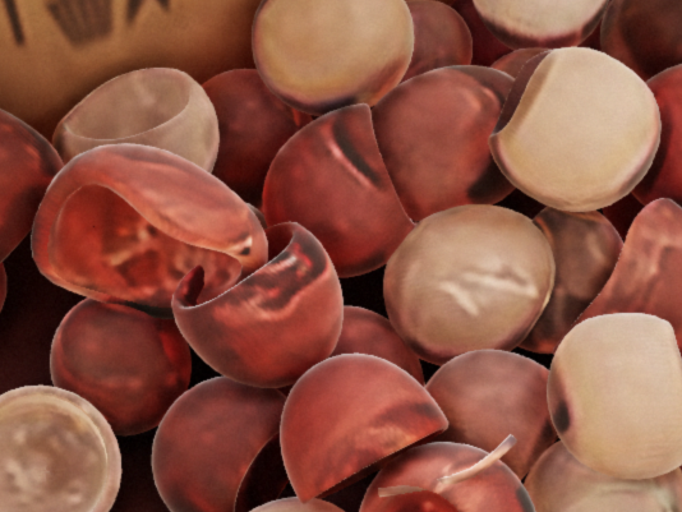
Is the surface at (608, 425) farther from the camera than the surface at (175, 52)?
No
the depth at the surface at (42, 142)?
About 286 mm
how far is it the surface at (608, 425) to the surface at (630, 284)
About 36 mm
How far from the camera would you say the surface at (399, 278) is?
About 295 mm
